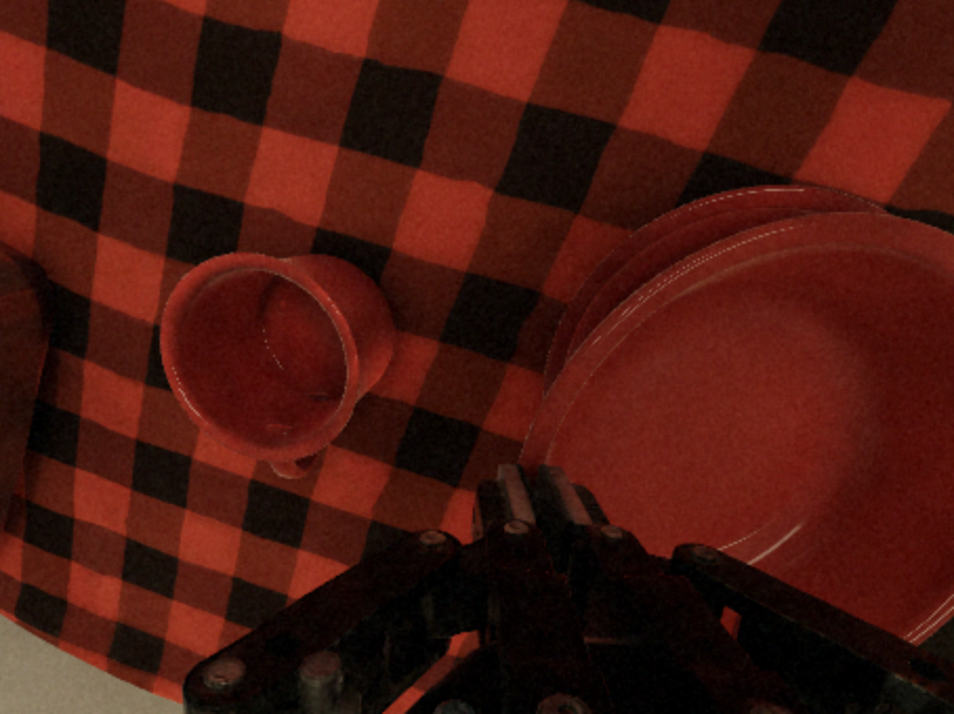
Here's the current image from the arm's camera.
Could you tell me the width of the red mug, in millimeters?
=> 89
The red mug — depth, in millimeters?
=> 307
